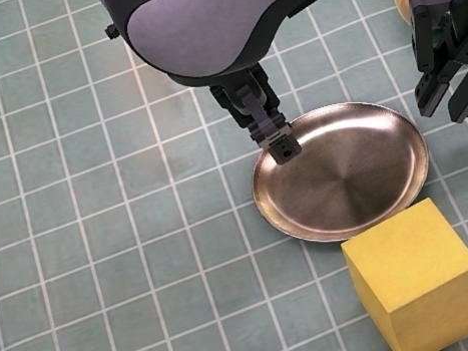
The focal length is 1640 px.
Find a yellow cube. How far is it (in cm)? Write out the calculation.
Location: (430, 284)
Edges: (386, 219), (452, 342)
Apparent size = √((452 − 386)² + (342 − 219)²) = 140 px
Real size ≈ 9.6 cm
Distance from the camera = focal length × real size ÷ apparent size = 1640 × 9.6 ÷ 140 = 112.5 cm
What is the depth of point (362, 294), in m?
1.142
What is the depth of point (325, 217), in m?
1.230
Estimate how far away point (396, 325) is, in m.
1.088
